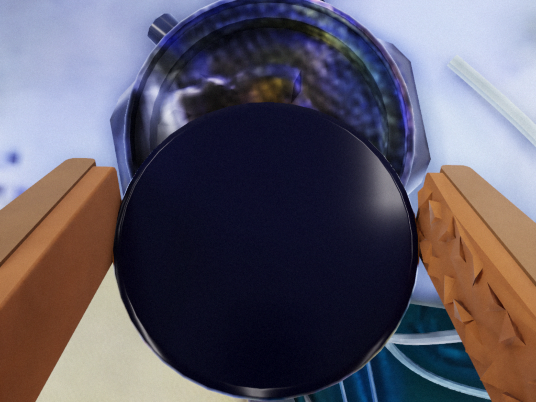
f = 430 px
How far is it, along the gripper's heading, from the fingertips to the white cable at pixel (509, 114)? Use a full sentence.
In the pointing direction, the distance still to close between the jaws and the white cable at pixel (509, 114) is 20 mm.
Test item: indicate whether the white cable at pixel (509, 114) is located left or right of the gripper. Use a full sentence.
The lateral correction needed for the white cable at pixel (509, 114) is to the right.
